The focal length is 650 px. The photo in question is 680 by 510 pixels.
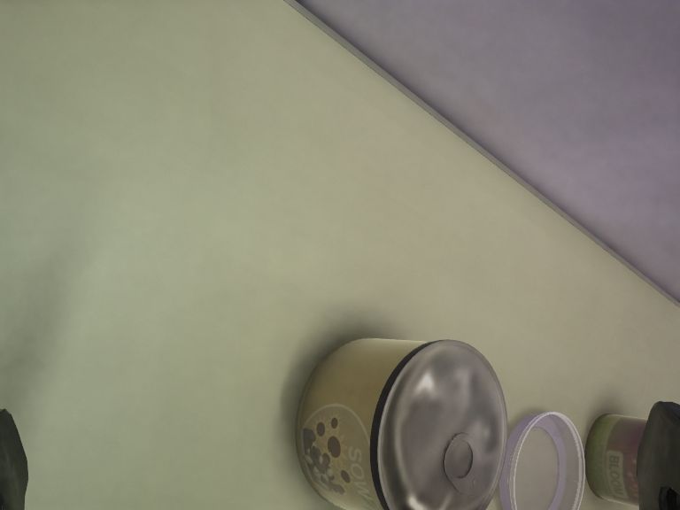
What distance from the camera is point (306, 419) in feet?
0.881

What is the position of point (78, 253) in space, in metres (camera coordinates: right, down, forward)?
(-0.088, 0.000, 0.220)

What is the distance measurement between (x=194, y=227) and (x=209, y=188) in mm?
17

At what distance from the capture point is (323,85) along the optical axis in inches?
11.59

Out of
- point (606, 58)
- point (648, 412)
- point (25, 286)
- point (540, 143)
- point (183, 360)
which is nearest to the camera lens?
point (25, 286)

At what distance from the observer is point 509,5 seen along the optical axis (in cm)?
26.0

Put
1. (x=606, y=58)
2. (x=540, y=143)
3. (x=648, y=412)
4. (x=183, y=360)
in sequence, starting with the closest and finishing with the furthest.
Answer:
(x=183, y=360) → (x=606, y=58) → (x=540, y=143) → (x=648, y=412)

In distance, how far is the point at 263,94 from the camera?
0.273 metres

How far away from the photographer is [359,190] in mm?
305

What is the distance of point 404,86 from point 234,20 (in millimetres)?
99

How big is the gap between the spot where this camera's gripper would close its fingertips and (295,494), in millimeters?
187

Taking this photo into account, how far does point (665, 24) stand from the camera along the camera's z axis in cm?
25.0

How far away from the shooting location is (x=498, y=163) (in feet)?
1.235

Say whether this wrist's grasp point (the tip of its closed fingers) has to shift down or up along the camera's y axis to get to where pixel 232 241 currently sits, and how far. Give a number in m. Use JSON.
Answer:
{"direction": "up", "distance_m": 0.034}

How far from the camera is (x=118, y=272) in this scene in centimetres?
22.9

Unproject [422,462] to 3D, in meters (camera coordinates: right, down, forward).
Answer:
(0.032, 0.079, 0.250)

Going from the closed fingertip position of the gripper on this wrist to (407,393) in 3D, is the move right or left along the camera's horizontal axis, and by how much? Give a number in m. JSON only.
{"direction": "right", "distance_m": 0.027}

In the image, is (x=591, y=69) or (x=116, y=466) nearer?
(x=116, y=466)

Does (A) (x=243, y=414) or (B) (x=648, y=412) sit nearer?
(A) (x=243, y=414)

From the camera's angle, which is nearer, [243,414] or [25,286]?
[25,286]

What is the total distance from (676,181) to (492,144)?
0.099 m

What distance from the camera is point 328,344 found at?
0.288 meters

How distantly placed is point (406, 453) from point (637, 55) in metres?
0.186

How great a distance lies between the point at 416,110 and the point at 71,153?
0.177 metres

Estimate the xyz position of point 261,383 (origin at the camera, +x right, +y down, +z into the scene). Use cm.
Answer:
(-3.2, 5.2, 26.4)

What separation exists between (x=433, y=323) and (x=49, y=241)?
0.190 metres

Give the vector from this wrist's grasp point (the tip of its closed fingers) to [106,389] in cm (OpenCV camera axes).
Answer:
(-7.8, 1.7, 12.4)
